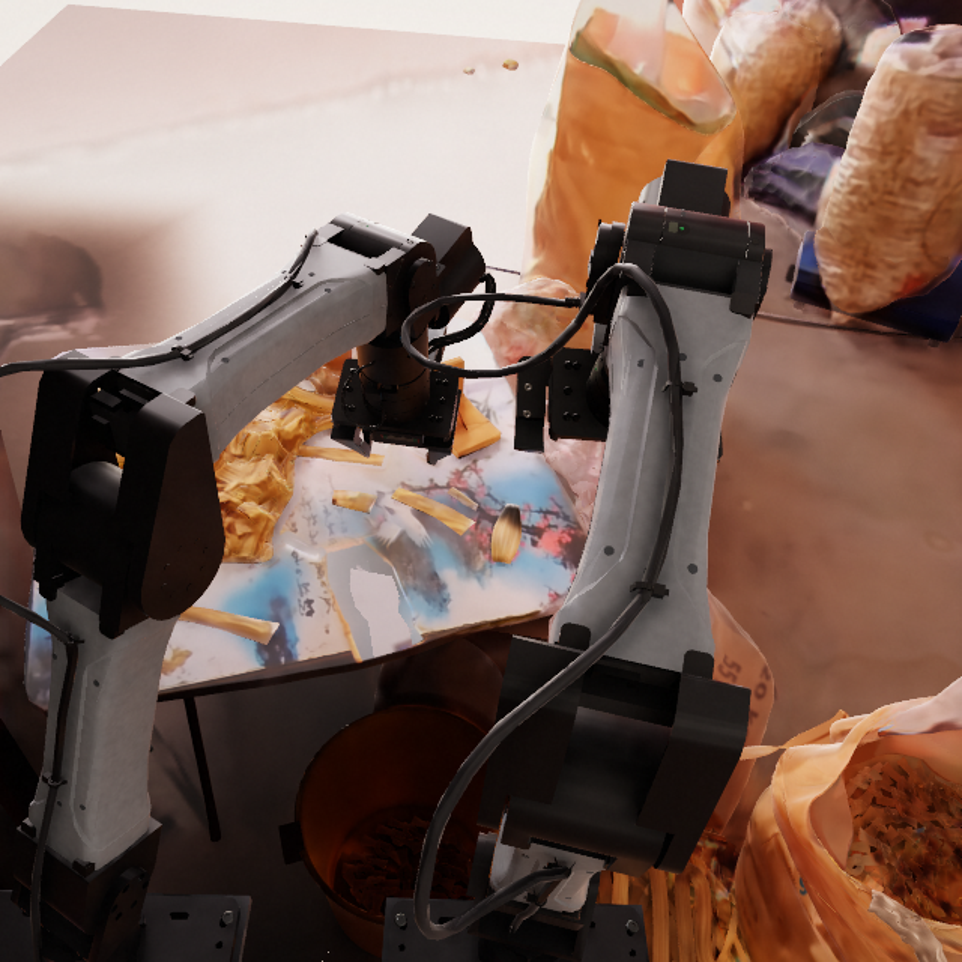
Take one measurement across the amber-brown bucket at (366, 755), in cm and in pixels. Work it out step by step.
True span ≈ 24.9 cm
Edges: (326, 898), (417, 706)
Apparent span = sqrt((417 - 326)^2 + (898 - 706)^2) = 212 px
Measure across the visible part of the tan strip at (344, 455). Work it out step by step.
True span ≈ 10.6 cm
Edges: (297, 450), (382, 459)
Apparent span = sqrt((382 - 297)^2 + (459 - 450)^2) = 85 px
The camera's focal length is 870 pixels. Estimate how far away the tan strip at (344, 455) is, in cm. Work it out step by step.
Distance from the camera = focal length * true span / apparent span = 870 * 10.6 / 85 = 108.5 cm
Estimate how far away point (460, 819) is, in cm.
123.7
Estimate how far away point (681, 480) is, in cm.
35.9
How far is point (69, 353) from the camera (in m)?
0.459
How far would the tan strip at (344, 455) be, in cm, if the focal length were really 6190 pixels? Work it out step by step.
Distance from the camera = focal length * true span / apparent span = 6190 * 10.6 / 85 = 771.9 cm
